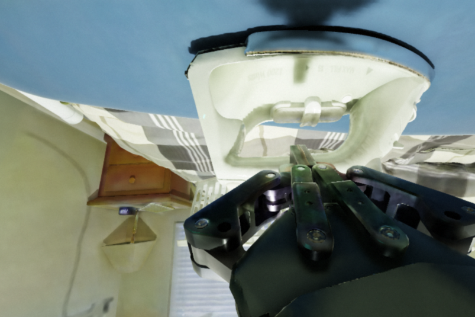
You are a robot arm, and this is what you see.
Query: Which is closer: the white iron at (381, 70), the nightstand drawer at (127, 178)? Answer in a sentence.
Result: In this photo, of the white iron at (381, 70) and the nightstand drawer at (127, 178), the one closer to the camera is the white iron.
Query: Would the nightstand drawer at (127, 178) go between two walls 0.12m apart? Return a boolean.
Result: False
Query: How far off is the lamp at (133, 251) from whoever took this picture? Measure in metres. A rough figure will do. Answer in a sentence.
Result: The estimated depth of the lamp at (133, 251) from the camera is 1.8m.
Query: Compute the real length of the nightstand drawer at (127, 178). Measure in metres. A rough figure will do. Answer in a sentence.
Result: Physically, the nightstand drawer at (127, 178) is about 0.5m in length.
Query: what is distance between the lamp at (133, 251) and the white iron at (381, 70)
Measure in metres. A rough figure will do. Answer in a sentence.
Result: The white iron at (381, 70) lies at a distance from the lamp at (133, 251) of about 2.1m.
